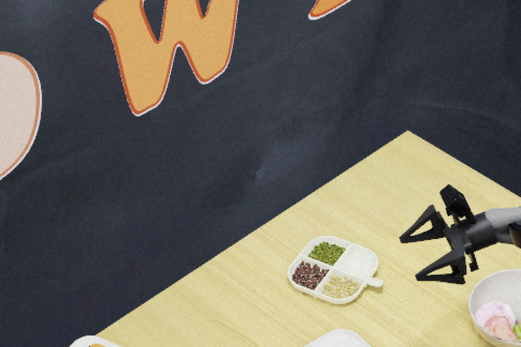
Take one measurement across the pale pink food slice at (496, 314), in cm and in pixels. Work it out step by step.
Actual span ≈ 7.4 cm
Endpoints: (474, 316), (513, 314)
Span in the image = √((513 - 474)² + (316 - 314)²) = 39 px
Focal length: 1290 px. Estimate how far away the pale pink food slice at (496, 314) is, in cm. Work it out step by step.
Depth = focal length · actual span / span in the image = 1290 · 7.4 / 39 = 244.8 cm
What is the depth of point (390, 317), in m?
2.46
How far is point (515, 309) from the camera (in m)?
2.46
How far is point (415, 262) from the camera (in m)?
2.56
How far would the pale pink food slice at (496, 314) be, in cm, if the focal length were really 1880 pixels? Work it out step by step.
Depth = focal length · actual span / span in the image = 1880 · 7.4 / 39 = 356.7 cm
